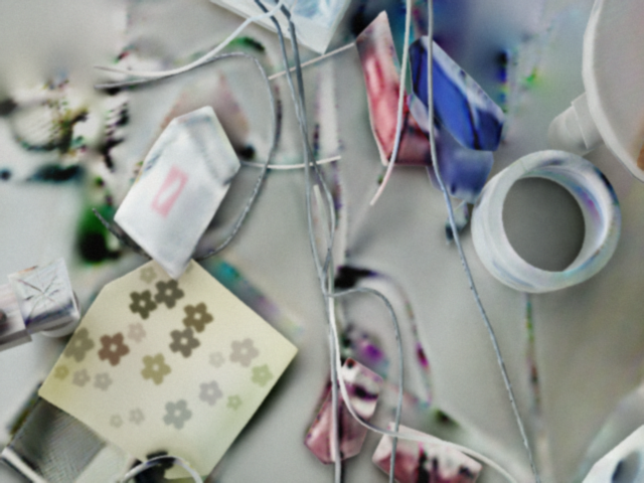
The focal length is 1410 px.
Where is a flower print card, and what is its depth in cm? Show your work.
Pixel: (162, 375)
Opposite edges: (88, 309), (251, 417)
Size in pixels = sqrt((251 - 88)^2 + (417 - 309)^2) = 196 px
Physical size ≈ 14.1 cm
Depth = focal length * physical size / size in pixels = 1410 * 14.1 / 196 = 101.4 cm
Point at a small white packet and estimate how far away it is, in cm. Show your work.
Pixel: (192, 189)
Opposite edges: (145, 251), (217, 118)
Size in pixels = sqrt((217 - 145)^2 + (251 - 118)^2) = 151 px
Physical size ≈ 11.1 cm
Depth = focal length * physical size / size in pixels = 1410 * 11.1 / 151 = 103.6 cm
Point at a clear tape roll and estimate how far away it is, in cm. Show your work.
Pixel: (605, 239)
Opposite edges: (474, 245), (616, 197)
Size in pixels = sqrt((616 - 474)^2 + (245 - 197)^2) = 150 px
Physical size ≈ 11.0 cm
Depth = focal length * physical size / size in pixels = 1410 * 11.0 / 150 = 103.4 cm
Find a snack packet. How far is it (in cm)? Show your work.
Pixel: (366, 395)
Opposite edges: (351, 402), (371, 370)
Size in pixels = sqrt((371 - 351)^2 + (402 - 370)^2) = 38 px
Physical size ≈ 2.8 cm
Depth = focal length * physical size / size in pixels = 1410 * 2.8 / 38 = 103.9 cm
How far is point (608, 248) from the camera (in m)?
1.02
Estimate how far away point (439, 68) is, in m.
1.03
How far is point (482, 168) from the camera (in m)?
1.06
